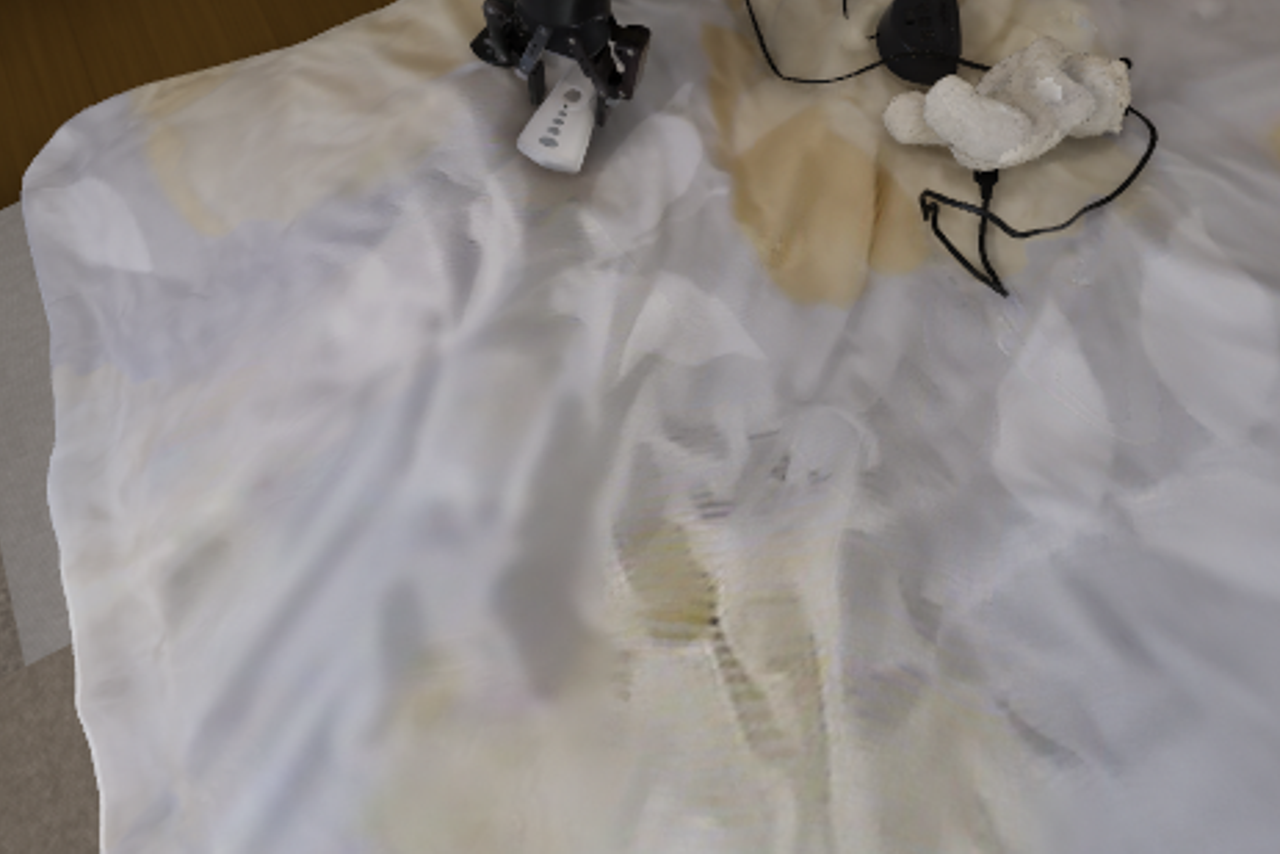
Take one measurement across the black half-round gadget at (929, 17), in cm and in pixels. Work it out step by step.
Physical size ≈ 6.9 cm
Endpoints: (879, 17), (958, 17)
Size in pixels = 958 - 879 = 79 px
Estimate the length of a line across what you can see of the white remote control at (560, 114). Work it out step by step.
Physical size ≈ 5.5 cm
Endpoints: (542, 102), (591, 135)
Size in pixels = sqrt((591 - 542)^2 + (135 - 102)^2) = 59 px
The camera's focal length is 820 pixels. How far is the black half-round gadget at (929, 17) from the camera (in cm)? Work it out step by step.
Distance from the camera = focal length * physical size / size in pixels = 820 * 6.9 / 79 = 71.6 cm
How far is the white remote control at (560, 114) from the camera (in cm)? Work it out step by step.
Distance from the camera = focal length * physical size / size in pixels = 820 * 5.5 / 59 = 76.4 cm
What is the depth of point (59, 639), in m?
1.327
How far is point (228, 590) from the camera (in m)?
0.619
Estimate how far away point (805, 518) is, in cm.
59.4
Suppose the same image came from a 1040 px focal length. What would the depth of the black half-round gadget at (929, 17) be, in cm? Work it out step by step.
Distance from the camera = focal length * physical size / size in pixels = 1040 * 6.9 / 79 = 90.8 cm
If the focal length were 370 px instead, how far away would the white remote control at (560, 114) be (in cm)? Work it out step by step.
Distance from the camera = focal length * physical size / size in pixels = 370 * 5.5 / 59 = 34.5 cm
